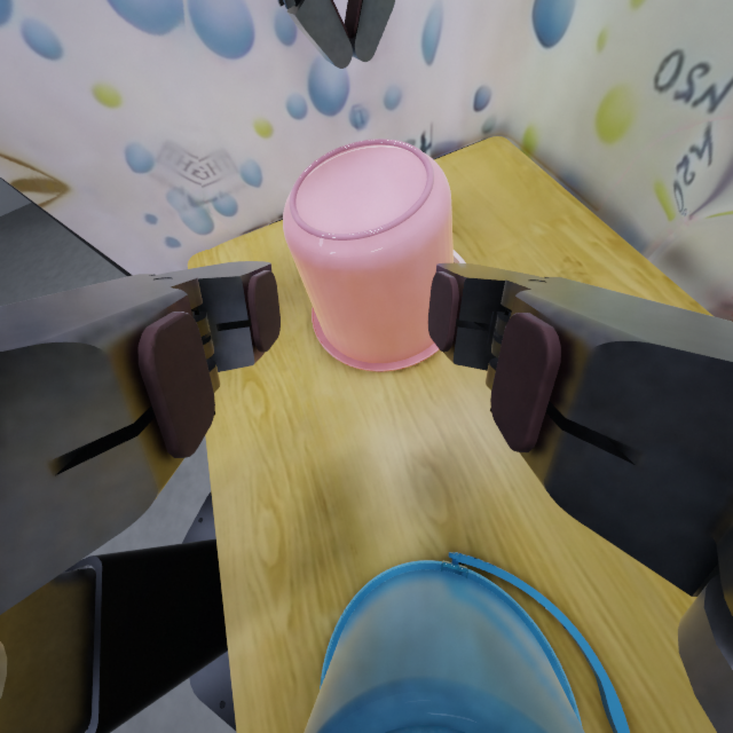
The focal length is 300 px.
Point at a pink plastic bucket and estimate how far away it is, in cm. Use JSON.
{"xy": [383, 197], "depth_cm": 26.1}
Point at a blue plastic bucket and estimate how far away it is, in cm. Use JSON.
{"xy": [474, 660], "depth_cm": 15.1}
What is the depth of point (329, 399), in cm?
38.1
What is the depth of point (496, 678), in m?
0.142
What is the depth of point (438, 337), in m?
0.129
